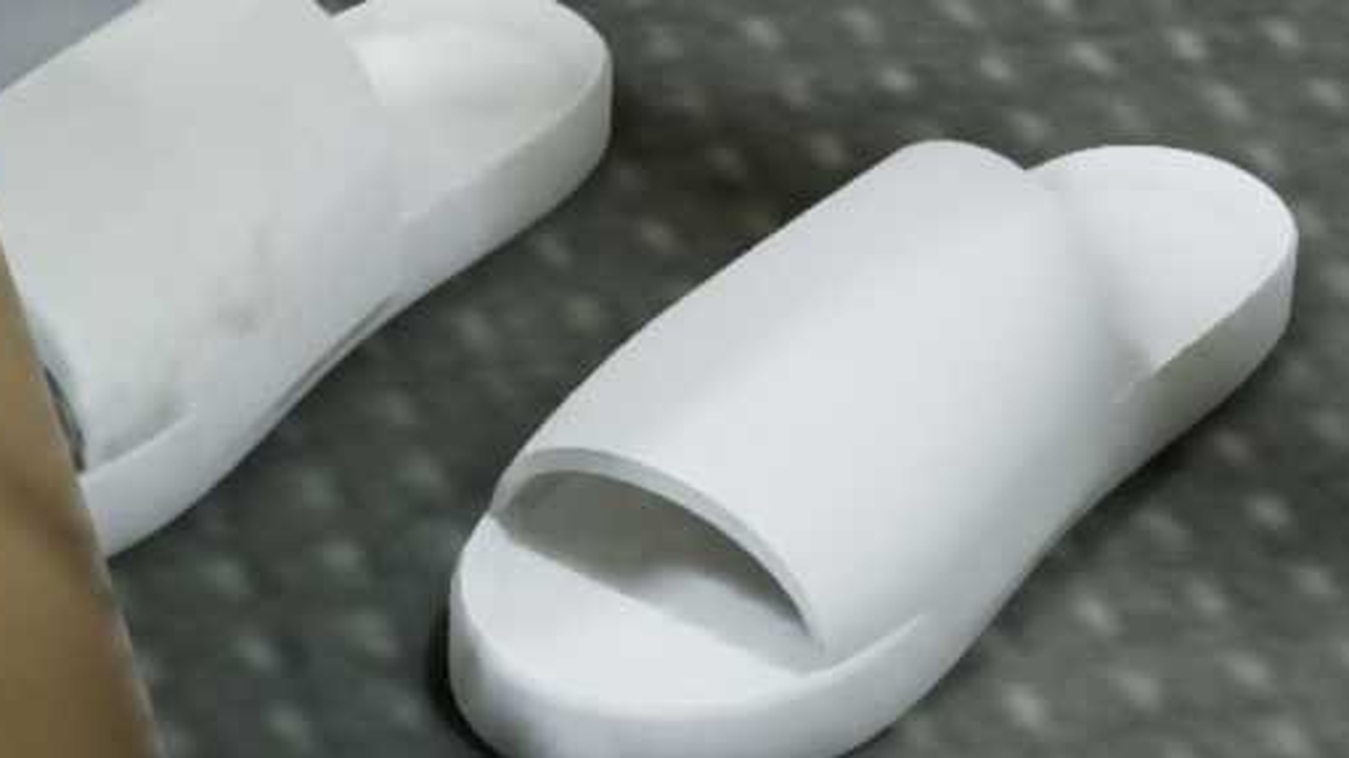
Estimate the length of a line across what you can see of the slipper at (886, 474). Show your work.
Physical span ≈ 9.4 cm
Edges: (701, 286), (1008, 598)
Apparent span = √((1008 − 701)² + (598 − 286)²) = 438 px
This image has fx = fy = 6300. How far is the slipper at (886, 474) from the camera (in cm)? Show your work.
Distance = focal length × physical span / apparent span = 6300 × 9.4 / 438 = 135.2 cm
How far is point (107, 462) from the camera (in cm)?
136.0
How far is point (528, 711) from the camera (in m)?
1.307
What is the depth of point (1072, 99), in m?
1.551
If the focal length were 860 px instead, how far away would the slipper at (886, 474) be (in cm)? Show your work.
Distance = focal length × physical span / apparent span = 860 × 9.4 / 438 = 18.5 cm
